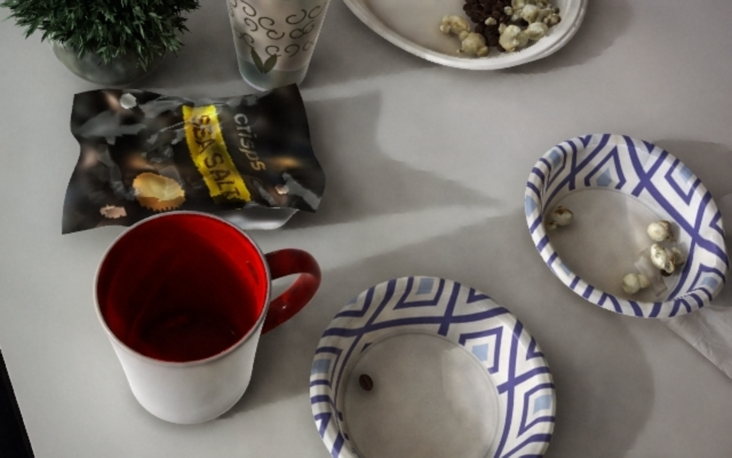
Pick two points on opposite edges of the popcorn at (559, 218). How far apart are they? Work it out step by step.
True size ≈ 2.1 cm
Opposite edges: (549, 229), (569, 209)
Size in pixels = √((569 - 549)² + (229 - 209)²) = 28 px
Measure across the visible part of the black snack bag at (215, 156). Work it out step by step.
True size ≈ 15.8 cm
Opposite edges: (77, 161), (314, 154)
Size in pixels = √((314 - 77)² + (161 - 154)²) = 237 px
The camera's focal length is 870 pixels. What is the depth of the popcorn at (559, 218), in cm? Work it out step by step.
Distance = focal length · true size / size in pixels = 870 · 2.1 / 28 = 65.2 cm
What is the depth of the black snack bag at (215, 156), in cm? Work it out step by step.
Distance = focal length · true size / size in pixels = 870 · 15.8 / 237 = 58.0 cm
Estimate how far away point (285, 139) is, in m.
0.61
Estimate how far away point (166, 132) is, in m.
0.59
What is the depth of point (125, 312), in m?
0.50
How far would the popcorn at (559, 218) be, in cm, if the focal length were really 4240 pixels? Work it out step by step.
Distance = focal length · true size / size in pixels = 4240 · 2.1 / 28 = 318.0 cm
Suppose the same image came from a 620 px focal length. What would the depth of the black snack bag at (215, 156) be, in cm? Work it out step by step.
Distance = focal length · true size / size in pixels = 620 · 15.8 / 237 = 41.3 cm
